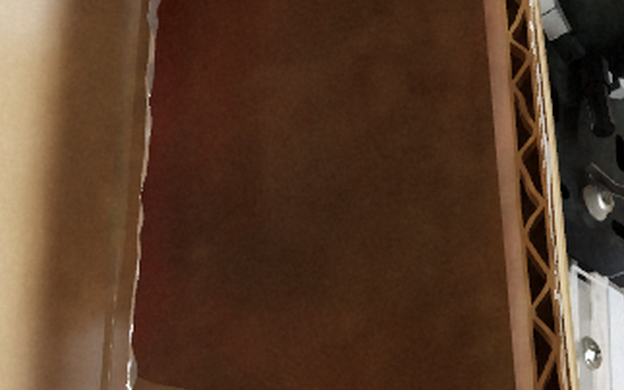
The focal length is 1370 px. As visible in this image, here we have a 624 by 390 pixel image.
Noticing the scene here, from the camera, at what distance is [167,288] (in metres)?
0.253

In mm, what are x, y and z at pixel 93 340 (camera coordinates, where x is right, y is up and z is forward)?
(-21, -14, 134)

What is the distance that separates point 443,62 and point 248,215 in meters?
0.048

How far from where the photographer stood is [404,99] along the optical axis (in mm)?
218

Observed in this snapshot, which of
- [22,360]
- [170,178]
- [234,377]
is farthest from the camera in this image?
[170,178]

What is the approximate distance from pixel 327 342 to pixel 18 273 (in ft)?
0.295

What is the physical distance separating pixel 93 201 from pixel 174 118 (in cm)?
13.1

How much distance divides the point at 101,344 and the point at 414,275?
0.078 m

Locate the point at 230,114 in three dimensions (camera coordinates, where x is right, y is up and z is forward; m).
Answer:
(-0.015, 0.015, 0.256)

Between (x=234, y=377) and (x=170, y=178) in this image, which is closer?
(x=234, y=377)

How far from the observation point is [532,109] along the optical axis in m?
0.130

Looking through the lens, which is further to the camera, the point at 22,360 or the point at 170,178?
the point at 170,178

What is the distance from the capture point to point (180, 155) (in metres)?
0.264

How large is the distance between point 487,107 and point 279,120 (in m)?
0.051

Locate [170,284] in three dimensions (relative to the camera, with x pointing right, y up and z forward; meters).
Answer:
(-0.026, -0.017, 0.253)

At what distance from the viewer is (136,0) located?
0.156m

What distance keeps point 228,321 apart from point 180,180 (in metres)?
0.038

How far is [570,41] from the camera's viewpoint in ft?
1.643

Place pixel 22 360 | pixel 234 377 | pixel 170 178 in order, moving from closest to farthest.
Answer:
pixel 22 360
pixel 234 377
pixel 170 178

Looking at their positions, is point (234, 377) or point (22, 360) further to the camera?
point (234, 377)

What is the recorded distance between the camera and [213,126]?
259mm

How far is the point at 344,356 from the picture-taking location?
0.687ft

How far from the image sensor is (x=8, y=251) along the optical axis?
0.130 m
